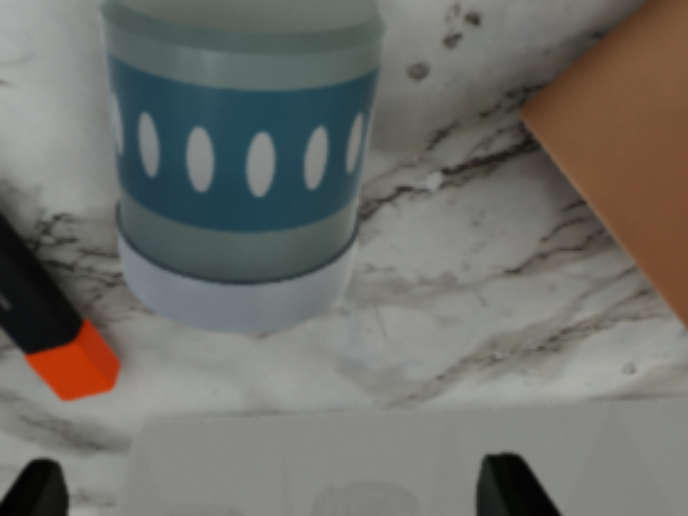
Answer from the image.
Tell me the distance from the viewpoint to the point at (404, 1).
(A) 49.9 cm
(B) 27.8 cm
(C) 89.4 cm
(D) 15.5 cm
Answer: D
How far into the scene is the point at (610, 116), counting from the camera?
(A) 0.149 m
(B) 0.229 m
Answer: A
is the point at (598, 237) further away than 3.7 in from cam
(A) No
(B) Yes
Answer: B
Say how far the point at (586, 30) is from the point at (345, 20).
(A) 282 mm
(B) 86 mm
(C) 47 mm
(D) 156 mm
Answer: B
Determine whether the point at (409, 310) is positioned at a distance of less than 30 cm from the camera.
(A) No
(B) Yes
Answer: B
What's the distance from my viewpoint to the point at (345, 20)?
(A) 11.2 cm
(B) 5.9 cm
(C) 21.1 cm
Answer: A
